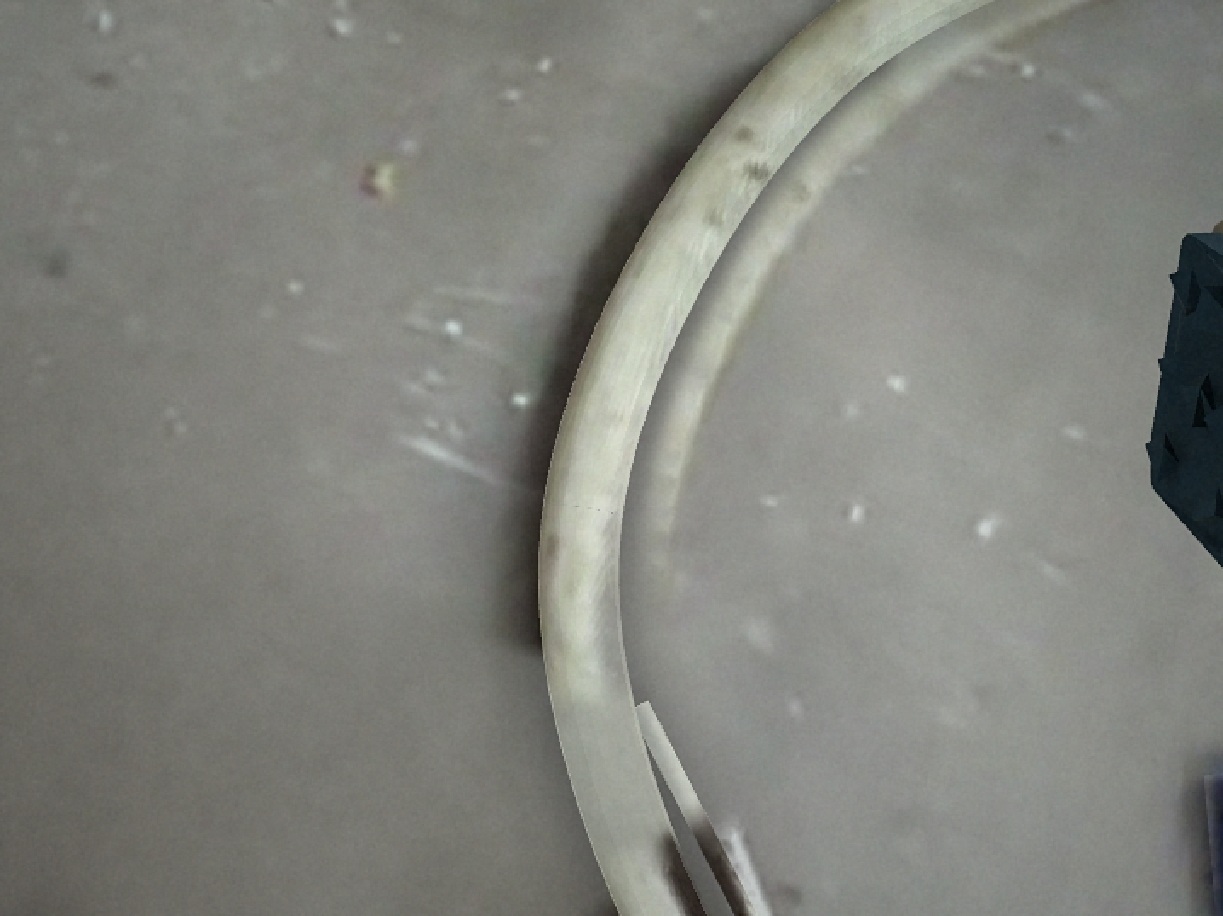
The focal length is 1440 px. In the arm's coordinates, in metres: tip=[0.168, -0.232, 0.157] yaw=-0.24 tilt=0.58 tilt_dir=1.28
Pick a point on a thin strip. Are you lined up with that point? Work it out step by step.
Thin strip: at (721, 864)
Going straight down, the gripper lands at: (552, 508)
Gap right in the image ≈ 0.017 m
Gap up in the image ≈ -0.041 m
Image right, in the arm's axes = (cos(yaw), sin(yaw)) = (cos(-0.24), sin(-0.24)) = (0.971, -0.238)
Image up, in the arm's axes = (-sin(yaw), cos(yaw)) = (0.238, 0.971)
Move = gap right × image right + gap up × image up = 0.017 × (0.971, -0.238) + (-0.041) × (0.238, 0.971) = (0.007, -0.044) m
Goal = tip + move = (0.168, -0.232) + (0.007, -0.044) = (0.175, -0.276) m
Length of the move = √(0.007² + (-0.044)²) = 0.045 m
Lined up (within 0.02 m)? 0.045 ≥ 0.02, so no
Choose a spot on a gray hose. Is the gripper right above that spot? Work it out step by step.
Gray hose: at (598, 734)
Going straight down, the gripper lands at: (552, 508)
Gap right in the image ≈ 0.004 m
Gap up in the image ≈ -0.025 m
Image right, in the arm's axes = (cos(yaw), sin(yaw)) = (cos(-0.24), sin(-0.24)) = (0.971, -0.238)
Image up, in the arm's axes = (-sin(yaw), cos(yaw)) = (0.238, 0.971)
Move = gap right × image right + gap up × image up = 0.004 × (0.971, -0.238) + (-0.025) × (0.238, 0.971) = (-0.002, -0.025) m
Goal = tip + move = (0.168, -0.232) + (-0.002, -0.025) = (0.166, -0.257) m
Length of the move = √((-0.002)² + (-0.025)²) = 0.025 m
Lined up (within 0.02 m)? 0.025 ≥ 0.02, so no
